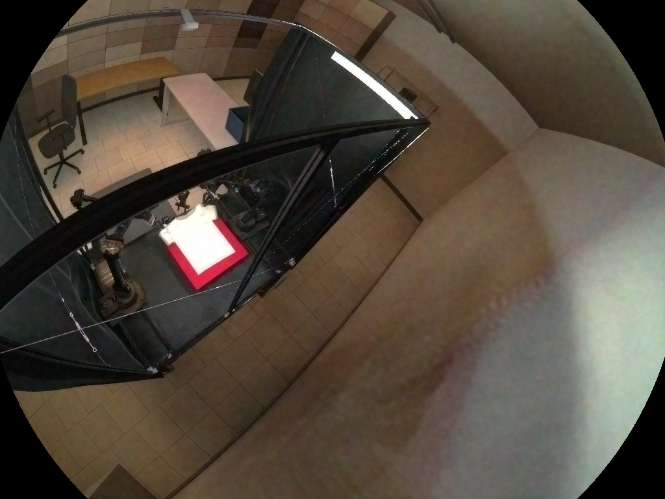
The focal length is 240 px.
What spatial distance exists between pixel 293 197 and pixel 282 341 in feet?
6.404

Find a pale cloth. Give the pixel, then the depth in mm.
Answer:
[202, 240], 1352 mm

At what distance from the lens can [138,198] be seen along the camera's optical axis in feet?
0.498

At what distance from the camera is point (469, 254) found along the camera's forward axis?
1.488 m

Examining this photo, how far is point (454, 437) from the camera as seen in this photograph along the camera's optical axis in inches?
18.47

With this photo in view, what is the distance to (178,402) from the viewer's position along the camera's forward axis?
55.10 inches

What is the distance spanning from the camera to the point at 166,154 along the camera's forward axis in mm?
2352

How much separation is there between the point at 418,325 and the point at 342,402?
0.595m

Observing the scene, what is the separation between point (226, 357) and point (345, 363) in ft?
3.482

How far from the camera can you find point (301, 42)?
0.891 m

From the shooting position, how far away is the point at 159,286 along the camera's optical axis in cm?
115.6

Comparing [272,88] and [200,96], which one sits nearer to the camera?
[272,88]

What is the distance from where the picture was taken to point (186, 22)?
0.396 metres

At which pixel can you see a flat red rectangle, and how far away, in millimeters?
(198,283), 1228 millimeters

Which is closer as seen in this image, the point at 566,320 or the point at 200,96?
the point at 566,320

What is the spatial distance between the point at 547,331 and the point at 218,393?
218.7 cm

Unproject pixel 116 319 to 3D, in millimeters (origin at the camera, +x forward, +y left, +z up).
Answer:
(907, 1188, -388)

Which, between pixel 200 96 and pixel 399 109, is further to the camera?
pixel 200 96

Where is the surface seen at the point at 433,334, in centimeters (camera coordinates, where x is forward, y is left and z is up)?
(106.2, -49.6, -41.6)
